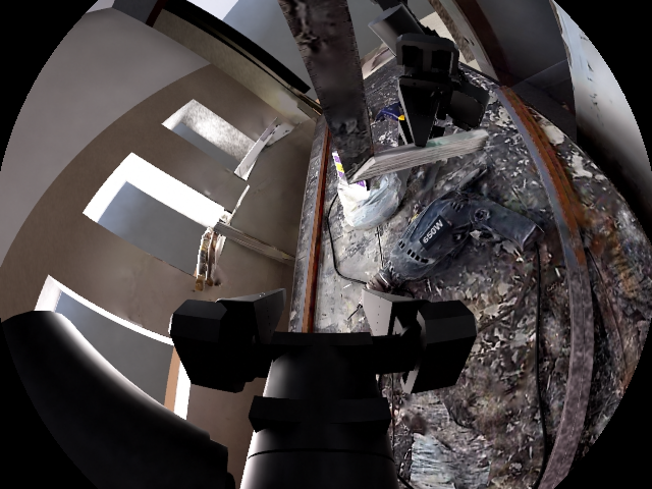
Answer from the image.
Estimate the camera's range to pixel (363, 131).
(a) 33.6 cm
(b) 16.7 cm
b
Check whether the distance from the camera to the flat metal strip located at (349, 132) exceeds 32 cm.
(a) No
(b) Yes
a
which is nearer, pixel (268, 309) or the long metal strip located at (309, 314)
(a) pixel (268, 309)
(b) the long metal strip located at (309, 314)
a
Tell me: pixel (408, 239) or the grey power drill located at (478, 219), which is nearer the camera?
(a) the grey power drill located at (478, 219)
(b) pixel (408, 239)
a
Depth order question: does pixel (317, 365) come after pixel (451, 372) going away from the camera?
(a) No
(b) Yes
a
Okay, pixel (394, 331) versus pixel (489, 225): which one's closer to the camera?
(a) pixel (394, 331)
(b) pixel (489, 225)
a
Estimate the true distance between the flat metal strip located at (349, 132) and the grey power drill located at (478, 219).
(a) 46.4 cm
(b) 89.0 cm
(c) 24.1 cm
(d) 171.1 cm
c
